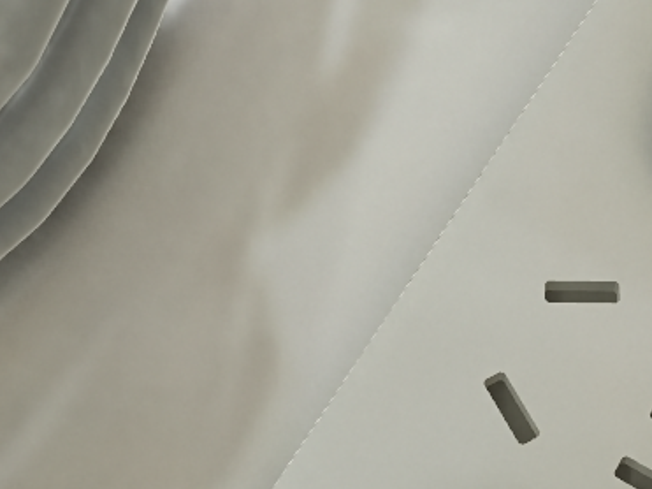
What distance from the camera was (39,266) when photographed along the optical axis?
0.535 feet

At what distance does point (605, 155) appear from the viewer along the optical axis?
4.98 inches

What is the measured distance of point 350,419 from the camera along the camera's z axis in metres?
0.118

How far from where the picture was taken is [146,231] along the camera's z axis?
0.164m

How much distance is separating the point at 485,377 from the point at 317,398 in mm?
38

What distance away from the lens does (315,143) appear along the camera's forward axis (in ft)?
0.546

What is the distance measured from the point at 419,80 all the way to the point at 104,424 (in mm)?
58

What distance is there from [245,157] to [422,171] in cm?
2.2

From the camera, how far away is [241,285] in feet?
0.523

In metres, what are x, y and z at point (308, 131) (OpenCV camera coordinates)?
(-0.002, -0.014, 0.167)

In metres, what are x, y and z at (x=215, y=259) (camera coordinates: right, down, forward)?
(-0.013, 0.002, 0.161)

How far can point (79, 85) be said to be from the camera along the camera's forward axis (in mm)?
143

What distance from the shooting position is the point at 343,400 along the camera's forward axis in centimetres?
11.9

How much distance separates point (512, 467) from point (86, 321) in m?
0.064

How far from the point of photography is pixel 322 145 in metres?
0.166

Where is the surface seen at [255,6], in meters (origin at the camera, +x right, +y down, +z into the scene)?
(-0.009, -0.031, 0.176)
